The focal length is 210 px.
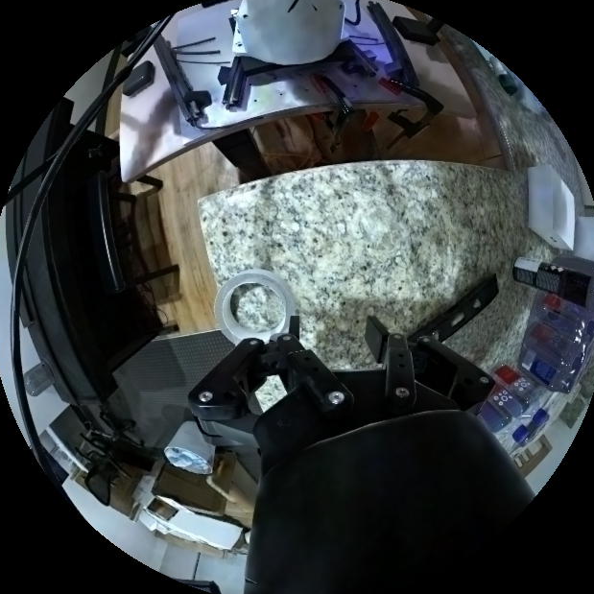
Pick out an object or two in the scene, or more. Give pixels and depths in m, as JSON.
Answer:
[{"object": "black seat", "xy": [94, 209], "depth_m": 0.587}, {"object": "black spray can", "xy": [539, 271], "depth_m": 0.185}]

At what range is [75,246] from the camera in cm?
71.5

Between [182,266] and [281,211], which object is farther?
[182,266]

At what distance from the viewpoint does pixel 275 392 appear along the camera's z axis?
31.6 centimetres

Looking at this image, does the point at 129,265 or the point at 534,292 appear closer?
the point at 534,292

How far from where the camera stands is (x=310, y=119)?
884 mm

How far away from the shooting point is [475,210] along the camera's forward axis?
231 millimetres

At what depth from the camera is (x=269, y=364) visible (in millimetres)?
115

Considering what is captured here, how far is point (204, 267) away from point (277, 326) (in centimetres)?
99.4

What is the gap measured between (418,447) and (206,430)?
0.253 feet

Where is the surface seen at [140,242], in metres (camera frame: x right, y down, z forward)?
(-0.994, -0.346, 1.072)

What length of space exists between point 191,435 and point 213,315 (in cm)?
103.6

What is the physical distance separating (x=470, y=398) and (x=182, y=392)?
69.56 inches

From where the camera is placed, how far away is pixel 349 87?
21.2 centimetres

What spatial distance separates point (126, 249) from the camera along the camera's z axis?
1.083 meters

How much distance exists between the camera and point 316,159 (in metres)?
0.948

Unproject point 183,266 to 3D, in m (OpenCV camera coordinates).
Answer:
(-0.660, -0.178, 1.116)
